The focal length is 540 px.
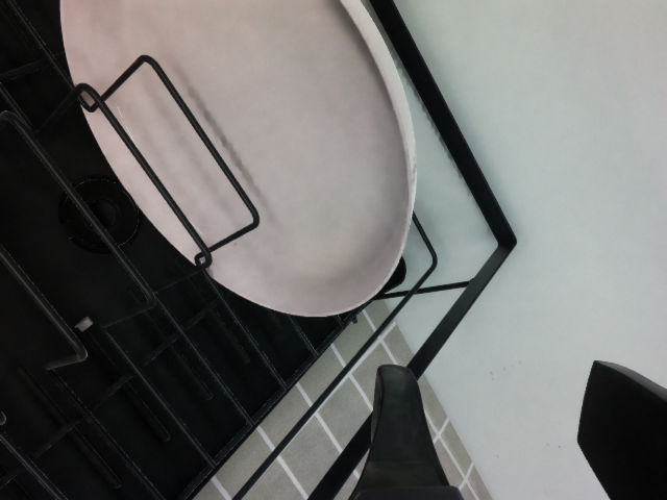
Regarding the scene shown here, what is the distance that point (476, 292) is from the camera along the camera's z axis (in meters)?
0.284

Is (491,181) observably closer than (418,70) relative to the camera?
No

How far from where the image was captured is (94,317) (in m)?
0.270

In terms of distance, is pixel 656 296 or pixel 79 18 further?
pixel 656 296

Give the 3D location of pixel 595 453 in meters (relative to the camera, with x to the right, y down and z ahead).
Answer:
(0.055, 0.043, 0.114)

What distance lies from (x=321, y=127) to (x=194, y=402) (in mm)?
172

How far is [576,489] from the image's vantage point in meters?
0.396

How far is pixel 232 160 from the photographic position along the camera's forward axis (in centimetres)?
25.5

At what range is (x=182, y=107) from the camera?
0.211m

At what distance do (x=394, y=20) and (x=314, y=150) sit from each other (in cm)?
10.7

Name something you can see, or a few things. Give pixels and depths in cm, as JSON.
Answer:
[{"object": "black dish rack", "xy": [433, 102], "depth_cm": 29.5}]

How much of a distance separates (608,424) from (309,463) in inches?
10.71

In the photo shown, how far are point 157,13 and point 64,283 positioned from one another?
135 mm

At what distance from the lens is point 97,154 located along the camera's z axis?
0.284m

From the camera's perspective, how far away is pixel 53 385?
0.830 feet

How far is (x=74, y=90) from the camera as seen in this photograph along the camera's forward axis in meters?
0.195

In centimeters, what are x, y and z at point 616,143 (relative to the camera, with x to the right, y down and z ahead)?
(13.5, -5.1, 25.8)

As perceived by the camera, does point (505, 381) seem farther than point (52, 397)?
Yes
